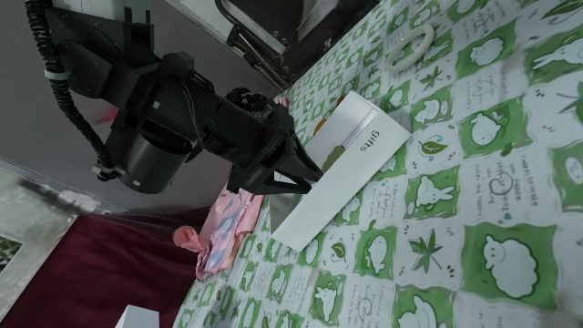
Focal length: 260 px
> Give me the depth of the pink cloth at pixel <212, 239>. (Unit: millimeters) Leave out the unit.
628
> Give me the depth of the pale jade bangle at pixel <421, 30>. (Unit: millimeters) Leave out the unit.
338
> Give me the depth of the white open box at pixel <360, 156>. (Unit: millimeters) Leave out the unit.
267
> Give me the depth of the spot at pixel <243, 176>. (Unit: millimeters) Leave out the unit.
277
